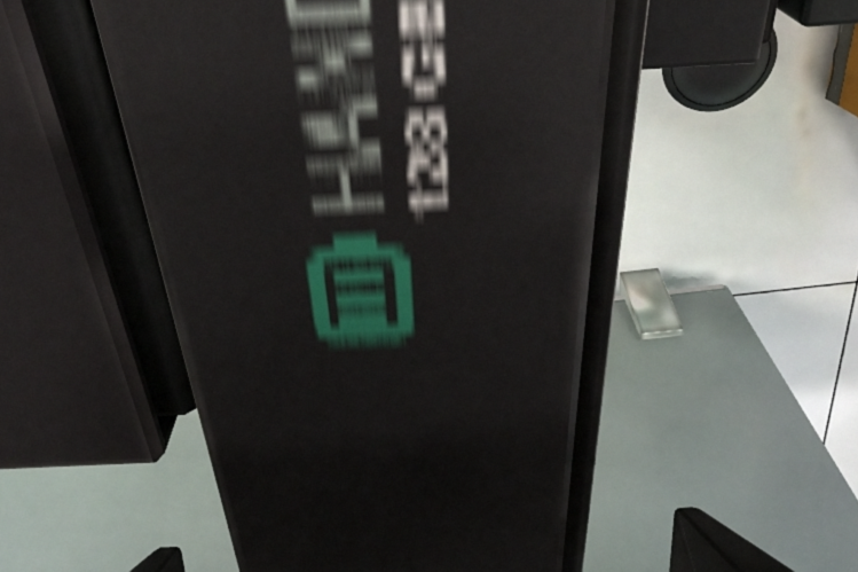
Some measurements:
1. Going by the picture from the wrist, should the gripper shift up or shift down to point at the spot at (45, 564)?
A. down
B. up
A. down
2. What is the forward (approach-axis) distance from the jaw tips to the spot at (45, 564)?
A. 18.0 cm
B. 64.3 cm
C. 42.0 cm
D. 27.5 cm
D. 27.5 cm
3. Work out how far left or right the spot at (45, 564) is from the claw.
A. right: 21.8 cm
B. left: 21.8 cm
B. left: 21.8 cm
